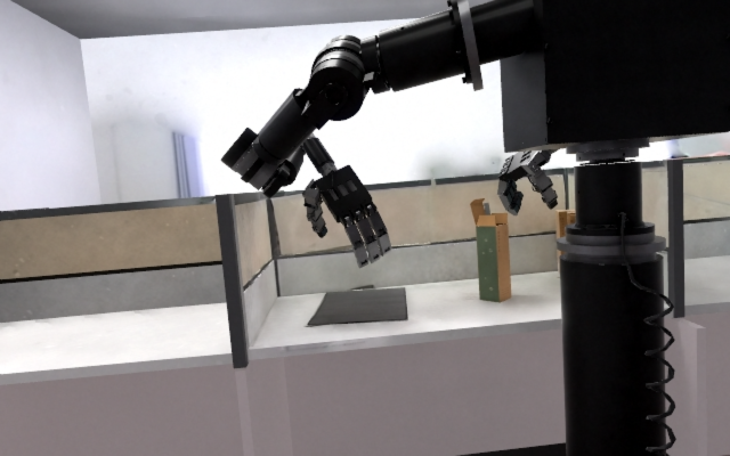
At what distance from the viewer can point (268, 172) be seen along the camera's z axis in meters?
1.011

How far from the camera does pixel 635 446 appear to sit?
751 millimetres

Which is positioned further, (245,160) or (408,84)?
(245,160)

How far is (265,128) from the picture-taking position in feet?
3.135

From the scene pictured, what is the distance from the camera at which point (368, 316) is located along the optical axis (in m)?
1.219

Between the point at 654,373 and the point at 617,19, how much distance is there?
21.42 inches

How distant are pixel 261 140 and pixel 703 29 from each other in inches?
30.15

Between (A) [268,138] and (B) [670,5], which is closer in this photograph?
(B) [670,5]

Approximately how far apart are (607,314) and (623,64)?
379mm

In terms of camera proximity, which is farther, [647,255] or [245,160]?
[245,160]

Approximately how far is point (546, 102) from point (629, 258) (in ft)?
0.913

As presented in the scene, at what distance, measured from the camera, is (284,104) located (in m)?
0.920

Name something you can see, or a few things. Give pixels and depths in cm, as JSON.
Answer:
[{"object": "open cardboard box", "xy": [499, 286], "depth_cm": 126.6}, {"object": "black mat", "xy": [366, 300], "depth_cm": 138.8}]

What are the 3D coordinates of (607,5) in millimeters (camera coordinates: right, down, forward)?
(349, -321, 677)

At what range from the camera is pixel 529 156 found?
1300mm

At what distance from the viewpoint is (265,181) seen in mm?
1013

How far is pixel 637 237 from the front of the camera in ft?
2.400

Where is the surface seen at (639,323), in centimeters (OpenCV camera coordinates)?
(42.7, 14.8, 73.2)
